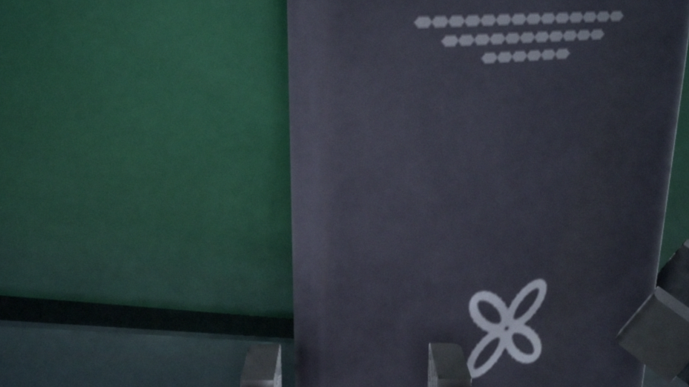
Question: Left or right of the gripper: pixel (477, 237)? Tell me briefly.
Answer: Right!

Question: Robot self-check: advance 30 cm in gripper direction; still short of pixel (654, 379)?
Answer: no

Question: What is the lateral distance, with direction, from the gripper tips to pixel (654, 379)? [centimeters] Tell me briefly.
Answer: Maybe 14.0 cm right.

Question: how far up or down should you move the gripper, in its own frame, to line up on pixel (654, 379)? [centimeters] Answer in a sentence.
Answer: You'd move 7.9 cm down.

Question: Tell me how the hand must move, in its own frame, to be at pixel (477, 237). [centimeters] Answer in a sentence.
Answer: Move the gripper 3.2 cm right, 3.1 cm up and 2.1 cm forward.

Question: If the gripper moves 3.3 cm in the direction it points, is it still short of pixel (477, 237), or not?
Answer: no

